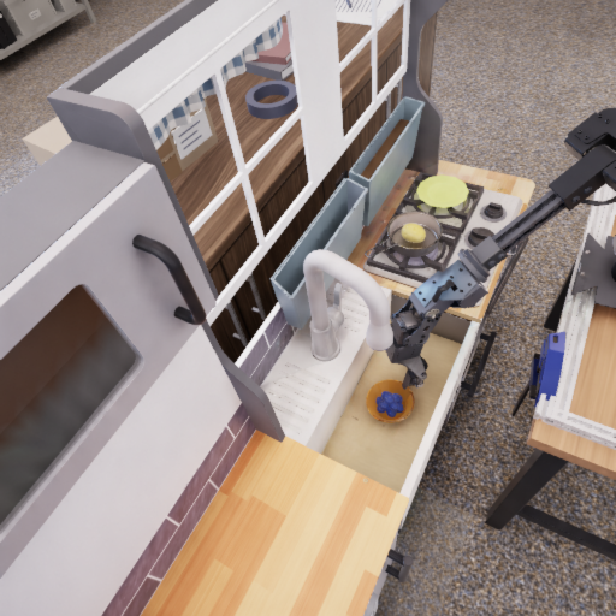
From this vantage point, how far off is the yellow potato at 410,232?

About 832 millimeters.

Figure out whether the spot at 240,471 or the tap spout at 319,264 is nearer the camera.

Going with the tap spout at 319,264.

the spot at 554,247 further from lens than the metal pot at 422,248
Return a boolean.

true

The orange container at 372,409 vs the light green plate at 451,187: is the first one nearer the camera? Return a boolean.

true

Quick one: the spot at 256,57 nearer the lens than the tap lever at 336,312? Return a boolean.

true

